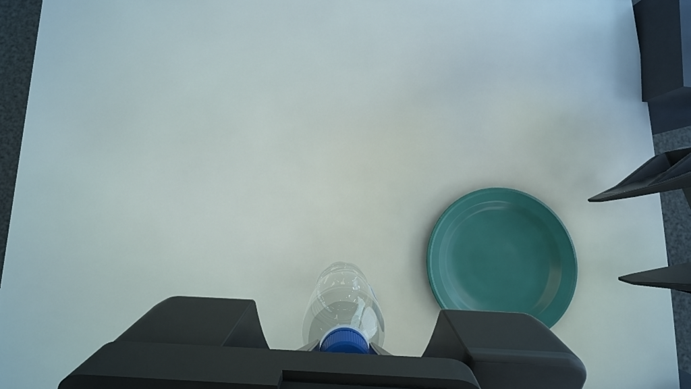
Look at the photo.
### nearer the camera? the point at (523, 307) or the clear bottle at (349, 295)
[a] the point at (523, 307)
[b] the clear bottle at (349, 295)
b

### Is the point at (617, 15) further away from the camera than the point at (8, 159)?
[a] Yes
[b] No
b

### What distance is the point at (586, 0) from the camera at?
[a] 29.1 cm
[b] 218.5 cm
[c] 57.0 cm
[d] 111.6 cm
a

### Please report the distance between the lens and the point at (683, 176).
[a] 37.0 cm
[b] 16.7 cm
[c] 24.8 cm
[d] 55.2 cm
b

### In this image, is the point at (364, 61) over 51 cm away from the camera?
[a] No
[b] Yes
a

